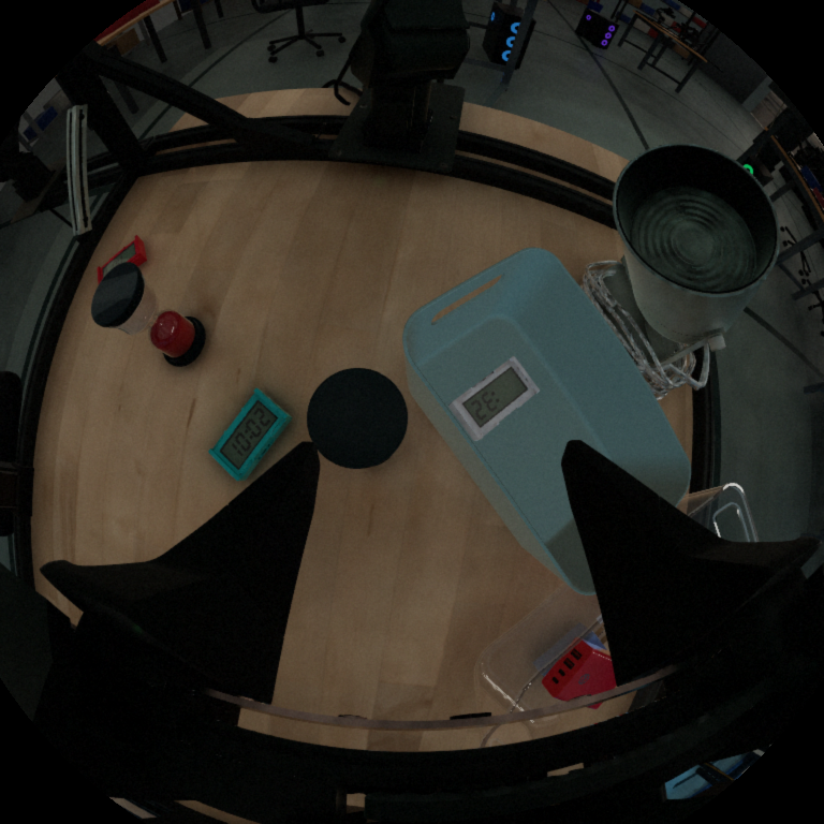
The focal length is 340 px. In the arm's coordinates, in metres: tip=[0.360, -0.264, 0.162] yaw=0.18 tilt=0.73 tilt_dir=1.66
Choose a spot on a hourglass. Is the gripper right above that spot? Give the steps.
Hourglass: at (124, 298)
Spot straight below the gripper: (408, 461)
Offset right in the image ~ -0.184 m
Offset up in the image ~ 0.089 m
Image right, in the arm's axes = (cos(yaw), sin(yaw)) = (cos(0.18), sin(0.18)) = (0.984, 0.179)
Image up, in the arm's axes = (-sin(yaw), cos(yaw)) = (-0.179, 0.984)
Move = offset right * image right + offset up * image up = -0.184 * (0.984, 0.179) + 0.089 * (-0.179, 0.984) = (-0.197, 0.055) m
Goal = tip + move = (0.360, -0.264) + (-0.197, 0.055) = (0.163, -0.209) m
Length of the move = sqrt((-0.197)**2 + 0.055**2) = 0.205 m
Lined up (within 0.02 m)? 0.205 >= 0.02, so no
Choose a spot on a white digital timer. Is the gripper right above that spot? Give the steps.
White digital timer: at (504, 388)
Spot straight below the gripper: (408, 461)
Offset right in the image ~ 0.070 m
Offset up in the image ~ 0.052 m
Image right, in the arm's axes = (cos(yaw), sin(yaw)) = (cos(0.18), sin(0.18)) = (0.984, 0.179)
Image up, in the arm's axes = (-sin(yaw), cos(yaw)) = (-0.179, 0.984)
Move = offset right * image right + offset up * image up = 0.070 * (0.984, 0.179) + 0.052 * (-0.179, 0.984) = (0.060, 0.064) m
Goal = tip + move = (0.360, -0.264) + (0.060, 0.064) = (0.420, -0.200) m
Length of the move = sqrt(0.060**2 + 0.064**2) = 0.088 m
Lined up (within 0.02 m)? 0.088 >= 0.02, so no
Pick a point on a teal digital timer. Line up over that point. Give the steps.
Teal digital timer: at (236, 442)
Spot straight below the gripper: (408, 461)
Offset right in the image ~ -0.129 m
Offset up in the image ~ 0.010 m
Image right, in the arm's axes = (cos(yaw), sin(yaw)) = (cos(0.18), sin(0.18)) = (0.984, 0.179)
Image up, in the arm's axes = (-sin(yaw), cos(yaw)) = (-0.179, 0.984)
Move = offset right * image right + offset up * image up = -0.129 * (0.984, 0.179) + 0.010 * (-0.179, 0.984) = (-0.129, -0.013) m
Goal = tip + move = (0.360, -0.264) + (-0.129, -0.013) = (0.231, -0.277) m
Length of the move = sqrt((-0.129)**2 + (-0.013)**2) = 0.130 m
Lined up already (within 0.02 m)? 0.130 >= 0.02, so no
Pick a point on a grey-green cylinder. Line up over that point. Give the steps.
Grey-green cylinder: at (695, 200)
Spot straight below the gripper: (408, 461)
Offset right in the image ~ 0.187 m
Offset up in the image ~ 0.164 m
Image right, in the arm's axes = (cos(yaw), sin(yaw)) = (cos(0.18), sin(0.18)) = (0.984, 0.179)
Image up, in the arm's axes = (-sin(yaw), cos(yaw)) = (-0.179, 0.984)
Move = offset right * image right + offset up * image up = 0.187 * (0.984, 0.179) + 0.164 * (-0.179, 0.984) = (0.155, 0.195) m
Goal = tip + move = (0.360, -0.264) + (0.155, 0.195) = (0.515, -0.069) m
Length of the move = sqrt(0.155**2 + 0.195**2) = 0.249 m
Lined up already (within 0.02 m)? 0.249 >= 0.02, so no
